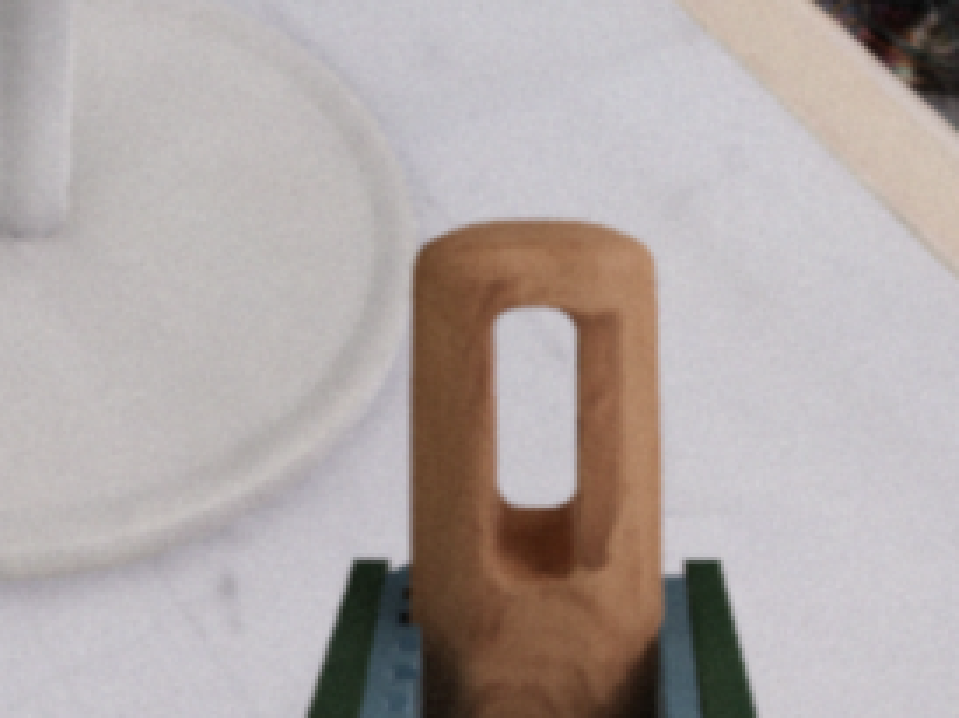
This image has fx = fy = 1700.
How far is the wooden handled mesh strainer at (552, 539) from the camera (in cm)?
15.6
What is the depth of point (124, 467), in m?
0.406
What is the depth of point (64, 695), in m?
0.375
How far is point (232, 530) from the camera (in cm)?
41.2
